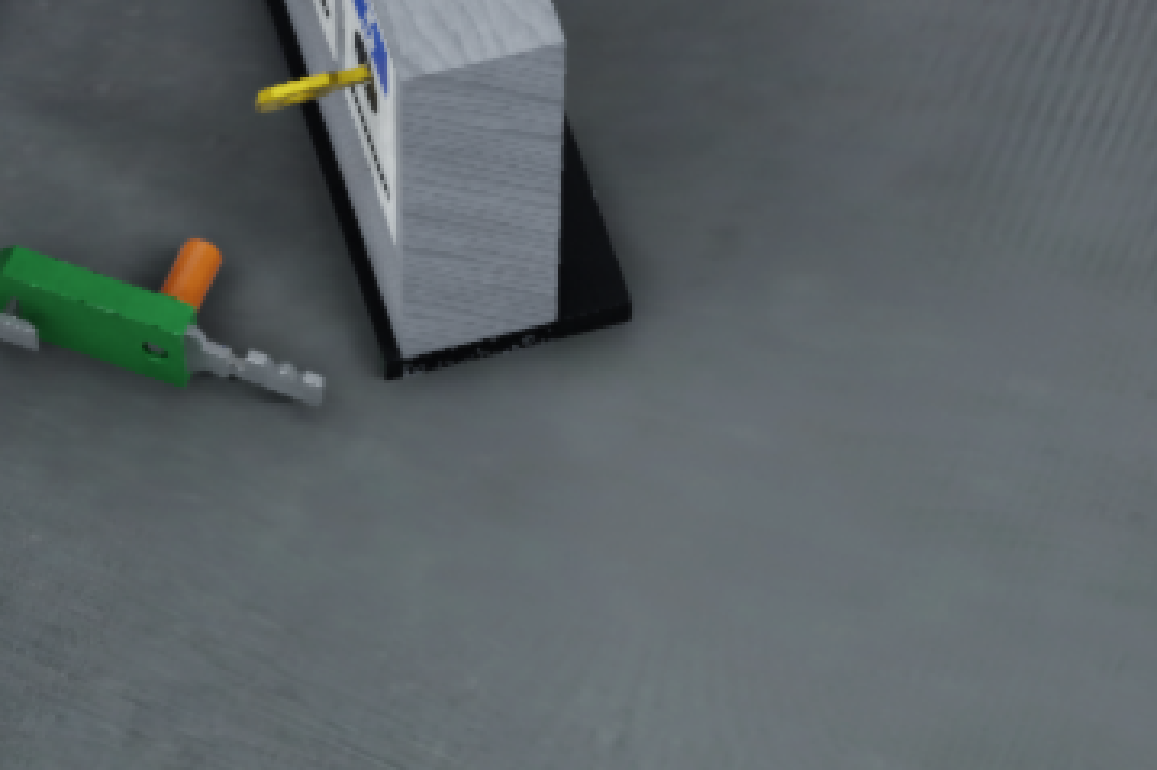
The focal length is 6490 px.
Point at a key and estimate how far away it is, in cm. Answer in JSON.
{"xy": [201, 352], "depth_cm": 209.6}
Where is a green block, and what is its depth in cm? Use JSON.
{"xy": [24, 278], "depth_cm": 209.3}
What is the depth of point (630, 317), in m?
2.125
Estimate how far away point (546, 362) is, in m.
2.120
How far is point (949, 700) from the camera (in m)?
2.058
